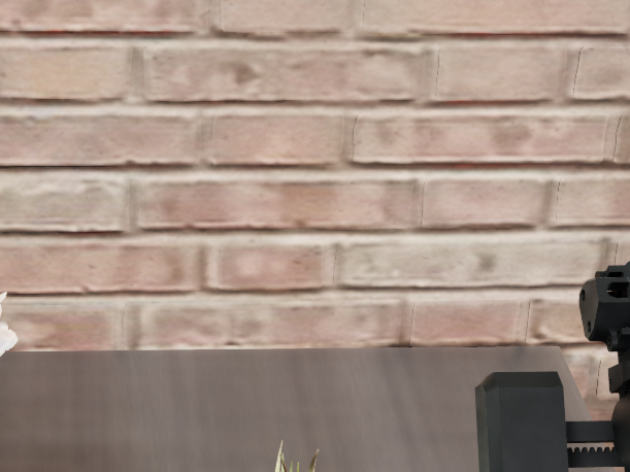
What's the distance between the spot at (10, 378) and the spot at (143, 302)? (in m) 0.14 meters.
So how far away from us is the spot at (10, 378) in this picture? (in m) 1.51 meters.
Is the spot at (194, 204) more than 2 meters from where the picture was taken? No.
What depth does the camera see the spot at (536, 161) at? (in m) 1.54 meters.
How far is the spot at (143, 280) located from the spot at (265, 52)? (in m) 0.24 meters.
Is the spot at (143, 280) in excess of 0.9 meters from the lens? Yes.
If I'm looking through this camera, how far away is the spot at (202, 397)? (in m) 1.51 meters.
